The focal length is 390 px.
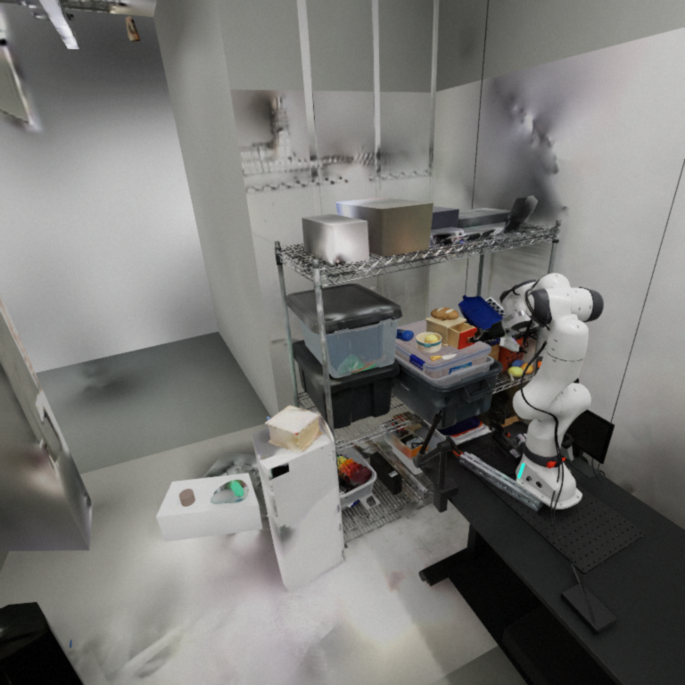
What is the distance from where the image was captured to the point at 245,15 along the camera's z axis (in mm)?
1993

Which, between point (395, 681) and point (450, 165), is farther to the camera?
point (450, 165)

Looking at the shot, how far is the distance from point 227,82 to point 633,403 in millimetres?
2650

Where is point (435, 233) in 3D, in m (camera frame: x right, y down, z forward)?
(0.432, -0.506, 1.820)

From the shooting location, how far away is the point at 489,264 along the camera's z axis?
2.542 m

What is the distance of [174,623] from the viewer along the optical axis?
1.815 meters

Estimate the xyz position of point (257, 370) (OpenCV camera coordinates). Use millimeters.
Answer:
(-716, 236, 3302)

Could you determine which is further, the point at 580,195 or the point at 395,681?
the point at 580,195

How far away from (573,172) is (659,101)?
1.328 feet

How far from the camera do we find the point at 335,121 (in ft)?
7.823

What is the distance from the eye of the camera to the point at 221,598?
1.909 metres

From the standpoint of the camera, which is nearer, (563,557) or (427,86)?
(563,557)

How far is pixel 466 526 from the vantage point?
7.220 feet

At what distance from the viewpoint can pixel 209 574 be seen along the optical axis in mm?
2021

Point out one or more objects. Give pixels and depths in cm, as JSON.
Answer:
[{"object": "translucent storage box", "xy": [339, 343], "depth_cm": 174.2}, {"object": "dark lid", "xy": [357, 299], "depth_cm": 195.4}]

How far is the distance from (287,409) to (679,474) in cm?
184.7

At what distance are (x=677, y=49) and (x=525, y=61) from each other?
0.703 metres

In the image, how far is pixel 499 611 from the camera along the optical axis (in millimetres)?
1704
